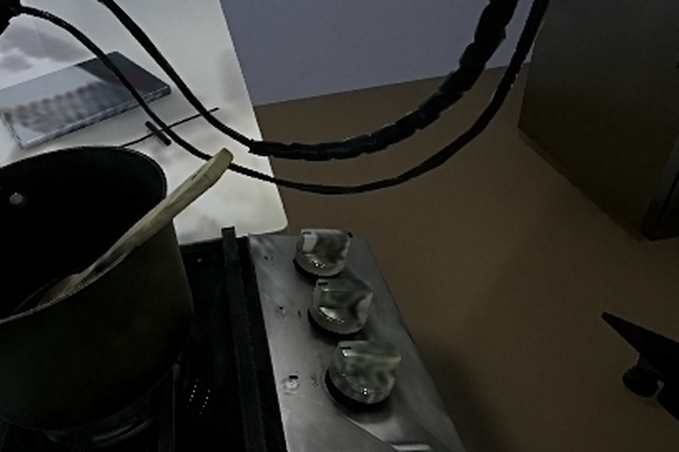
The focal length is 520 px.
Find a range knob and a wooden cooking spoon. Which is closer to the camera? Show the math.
Range knob: pixel (371, 374), depth ≈ 39.4 cm
Wooden cooking spoon: pixel (153, 218), depth ≈ 28.1 cm
Compare the depths: 28.1 < 39.4
Answer: wooden cooking spoon
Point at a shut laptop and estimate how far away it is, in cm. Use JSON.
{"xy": [69, 97], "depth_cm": 90.5}
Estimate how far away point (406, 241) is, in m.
1.890
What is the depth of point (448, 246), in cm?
184.5
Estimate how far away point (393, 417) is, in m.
0.394
